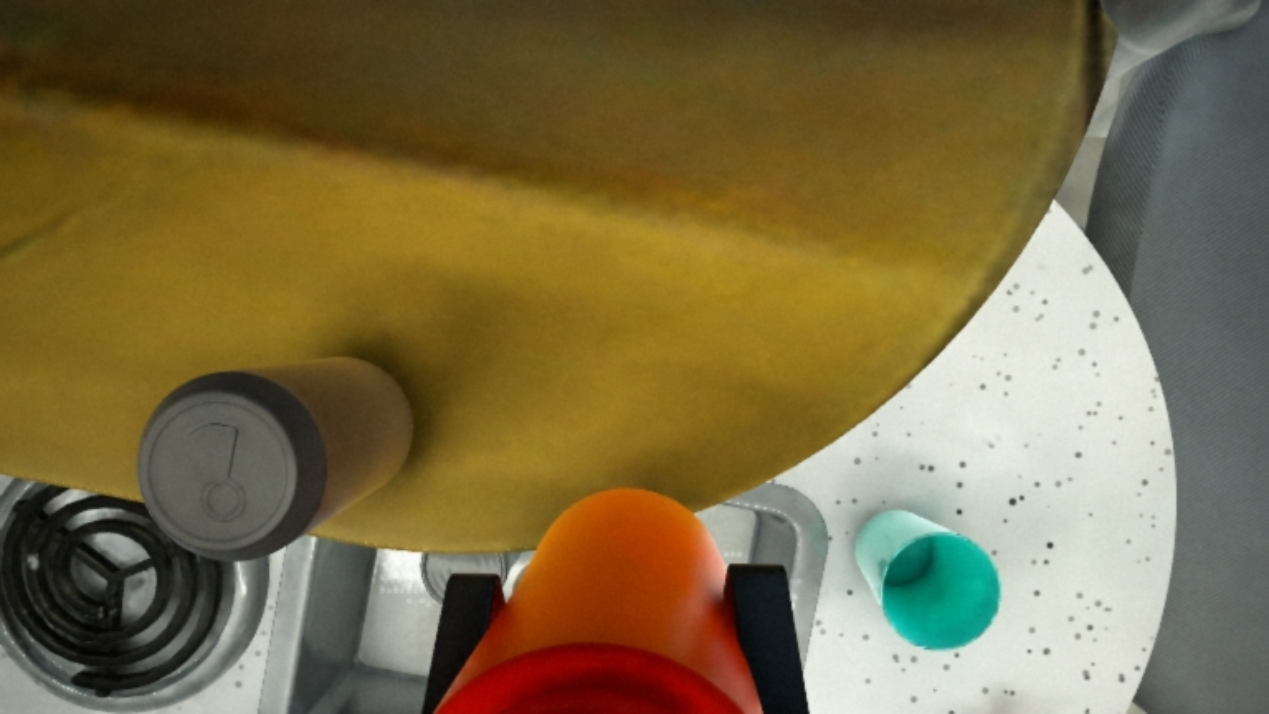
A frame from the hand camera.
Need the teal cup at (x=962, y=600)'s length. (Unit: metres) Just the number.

0.067

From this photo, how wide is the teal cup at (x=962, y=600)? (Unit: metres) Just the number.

0.047

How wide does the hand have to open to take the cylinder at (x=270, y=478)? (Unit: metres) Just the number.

0.026

